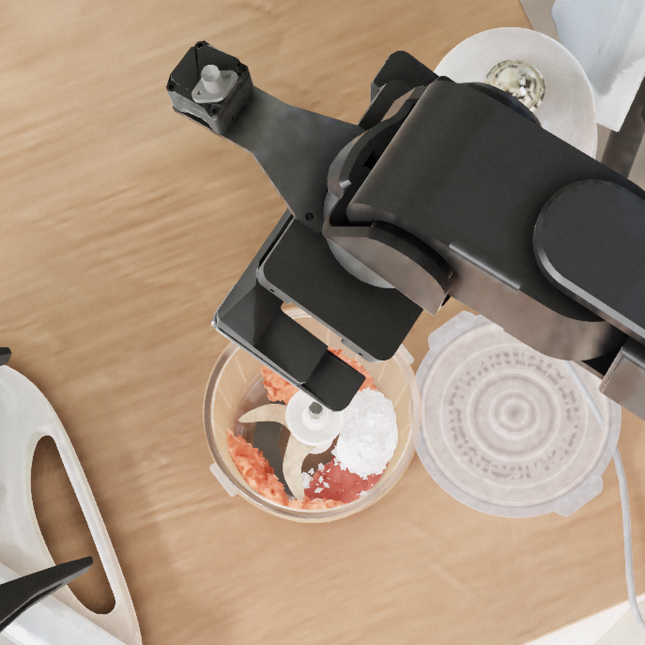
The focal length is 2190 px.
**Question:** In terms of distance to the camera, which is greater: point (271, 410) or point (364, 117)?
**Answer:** point (271, 410)

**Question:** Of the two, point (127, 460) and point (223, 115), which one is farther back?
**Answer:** point (127, 460)

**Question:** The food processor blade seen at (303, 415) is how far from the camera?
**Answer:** approx. 101.7 cm

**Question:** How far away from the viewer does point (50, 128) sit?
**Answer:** approx. 112.1 cm

